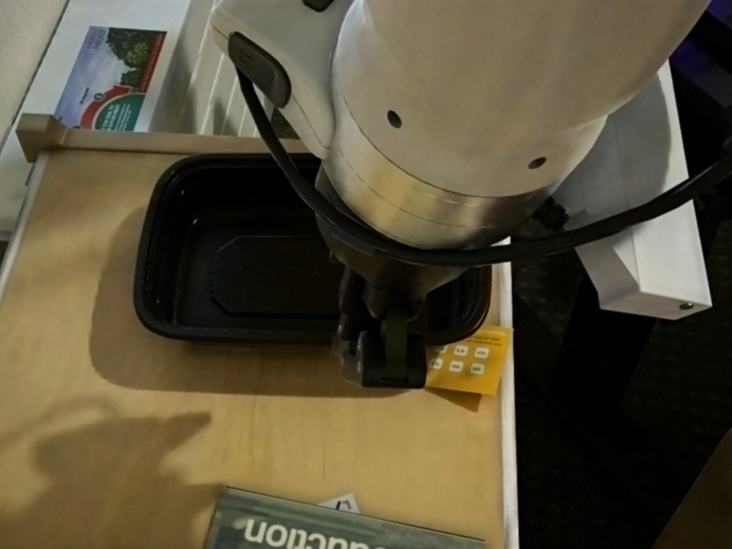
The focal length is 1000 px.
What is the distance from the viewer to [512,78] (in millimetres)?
242

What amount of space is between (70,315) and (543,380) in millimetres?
820

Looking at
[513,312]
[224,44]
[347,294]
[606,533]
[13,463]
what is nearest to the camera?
[224,44]

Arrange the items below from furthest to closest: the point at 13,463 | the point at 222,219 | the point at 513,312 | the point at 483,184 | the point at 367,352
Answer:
the point at 513,312, the point at 222,219, the point at 13,463, the point at 367,352, the point at 483,184

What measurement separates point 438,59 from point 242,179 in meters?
0.45

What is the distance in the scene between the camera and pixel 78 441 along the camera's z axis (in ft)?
1.97

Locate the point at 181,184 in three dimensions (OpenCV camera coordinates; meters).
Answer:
(-0.127, -0.061, 0.678)

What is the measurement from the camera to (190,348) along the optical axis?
640mm

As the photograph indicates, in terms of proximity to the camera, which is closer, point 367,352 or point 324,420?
point 367,352

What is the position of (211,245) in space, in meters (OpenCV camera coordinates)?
(-0.107, -0.020, 0.686)

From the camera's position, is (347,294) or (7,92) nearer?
(347,294)

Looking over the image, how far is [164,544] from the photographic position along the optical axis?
564 mm

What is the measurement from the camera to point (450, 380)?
622mm

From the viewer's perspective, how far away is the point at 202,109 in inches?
41.98

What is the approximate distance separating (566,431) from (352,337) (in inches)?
35.87

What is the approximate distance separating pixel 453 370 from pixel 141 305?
0.649 ft

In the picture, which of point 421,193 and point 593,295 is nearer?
point 421,193

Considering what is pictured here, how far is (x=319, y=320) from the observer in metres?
0.65

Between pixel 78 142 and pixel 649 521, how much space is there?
0.85 metres

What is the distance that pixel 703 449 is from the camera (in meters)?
1.37

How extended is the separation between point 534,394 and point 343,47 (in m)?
1.17

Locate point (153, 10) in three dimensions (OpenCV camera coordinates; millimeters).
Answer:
(-208, -258, 967)

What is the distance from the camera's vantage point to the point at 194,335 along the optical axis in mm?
596
